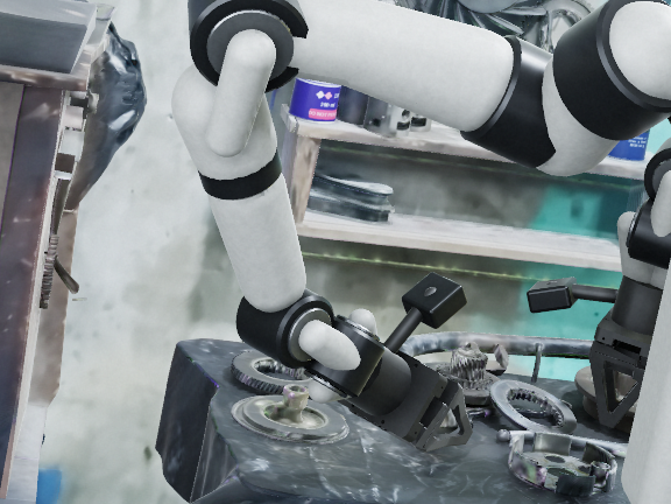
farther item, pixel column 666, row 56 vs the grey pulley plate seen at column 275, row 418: the grey pulley plate seen at column 275, row 418
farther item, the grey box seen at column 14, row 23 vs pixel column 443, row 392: the grey box seen at column 14, row 23
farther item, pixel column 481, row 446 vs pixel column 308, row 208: pixel column 308, row 208
